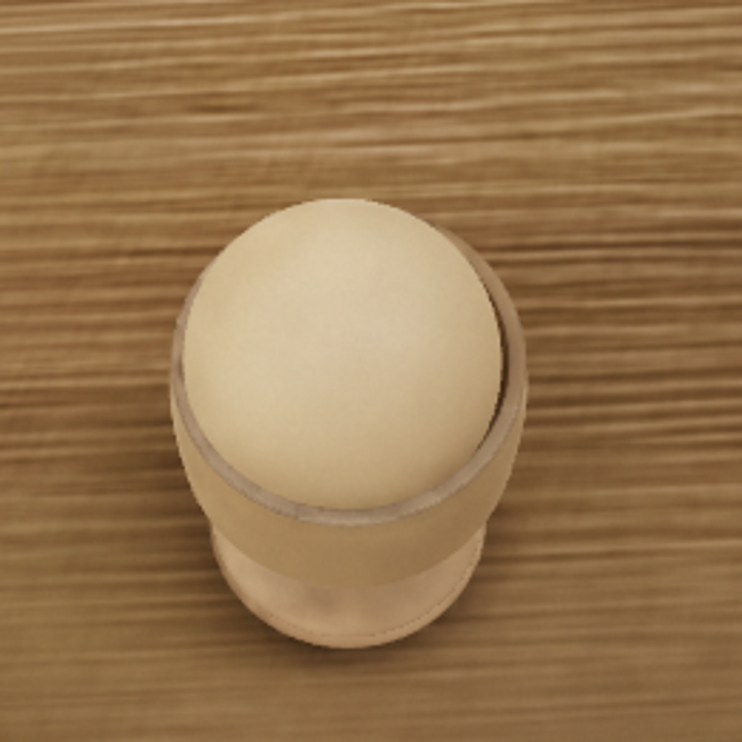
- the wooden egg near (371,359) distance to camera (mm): 325
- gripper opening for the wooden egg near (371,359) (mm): 40
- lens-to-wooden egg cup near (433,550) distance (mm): 349
